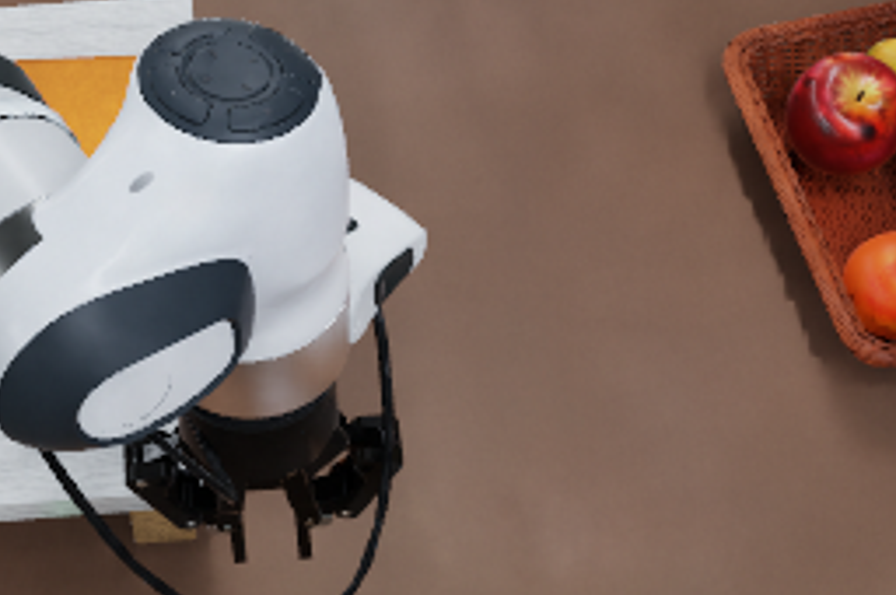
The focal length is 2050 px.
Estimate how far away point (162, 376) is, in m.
0.79
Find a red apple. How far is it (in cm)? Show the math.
Position in the image: (845, 138)
Edges: (847, 52), (847, 175)
Apparent size = 175 − 52 = 123 px
Actual size ≈ 8.4 cm
Depth = focal length × actual size ÷ apparent size = 2050 × 8.4 ÷ 123 = 140.0 cm
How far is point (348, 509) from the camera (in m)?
1.02
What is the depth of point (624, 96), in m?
1.53
